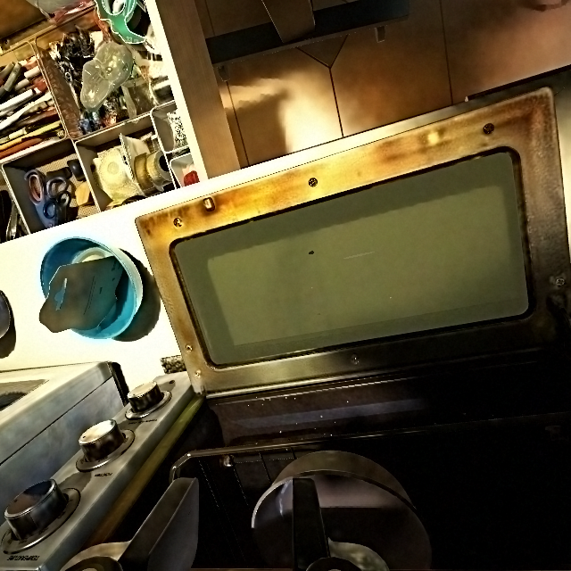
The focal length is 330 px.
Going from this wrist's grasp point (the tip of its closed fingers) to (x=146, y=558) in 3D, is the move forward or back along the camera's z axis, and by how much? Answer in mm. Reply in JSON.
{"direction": "back", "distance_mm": 35}

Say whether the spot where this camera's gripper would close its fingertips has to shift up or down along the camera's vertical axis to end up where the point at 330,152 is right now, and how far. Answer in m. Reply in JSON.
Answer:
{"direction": "up", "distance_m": 0.198}

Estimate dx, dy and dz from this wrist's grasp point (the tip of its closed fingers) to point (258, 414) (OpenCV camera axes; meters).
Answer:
(-0.015, 0.065, 0.240)

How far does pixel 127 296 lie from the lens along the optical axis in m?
0.408

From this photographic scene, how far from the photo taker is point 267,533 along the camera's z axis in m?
0.244

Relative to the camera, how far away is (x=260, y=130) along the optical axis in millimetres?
1206

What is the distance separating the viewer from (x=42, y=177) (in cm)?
59.6

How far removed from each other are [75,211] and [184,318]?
444 mm

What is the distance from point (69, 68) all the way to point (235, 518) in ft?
2.209

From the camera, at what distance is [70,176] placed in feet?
1.950

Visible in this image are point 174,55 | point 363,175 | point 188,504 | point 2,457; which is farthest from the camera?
point 174,55

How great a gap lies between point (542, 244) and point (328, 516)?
0.269 metres

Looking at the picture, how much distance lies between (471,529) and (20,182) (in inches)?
32.94

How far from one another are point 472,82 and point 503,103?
3.472 feet

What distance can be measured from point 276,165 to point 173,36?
236 mm

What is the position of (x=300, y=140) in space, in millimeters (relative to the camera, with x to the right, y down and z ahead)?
(53, -522, 1190)

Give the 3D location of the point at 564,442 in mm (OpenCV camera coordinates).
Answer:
(241, 136, 286)

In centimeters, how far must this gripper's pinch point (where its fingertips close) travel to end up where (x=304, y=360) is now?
21.6

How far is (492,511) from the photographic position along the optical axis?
32.4 cm

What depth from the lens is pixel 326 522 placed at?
10.49 inches

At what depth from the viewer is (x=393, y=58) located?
3.504 feet

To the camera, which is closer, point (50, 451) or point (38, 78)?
point (50, 451)

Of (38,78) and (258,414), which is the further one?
(38,78)

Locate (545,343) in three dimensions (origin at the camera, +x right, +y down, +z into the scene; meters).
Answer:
(0.209, 0.047, 0.265)

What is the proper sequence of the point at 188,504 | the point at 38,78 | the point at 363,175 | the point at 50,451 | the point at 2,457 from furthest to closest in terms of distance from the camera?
the point at 38,78 → the point at 50,451 → the point at 2,457 → the point at 363,175 → the point at 188,504

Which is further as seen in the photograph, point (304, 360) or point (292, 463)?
point (304, 360)

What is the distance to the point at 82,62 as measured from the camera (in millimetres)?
488
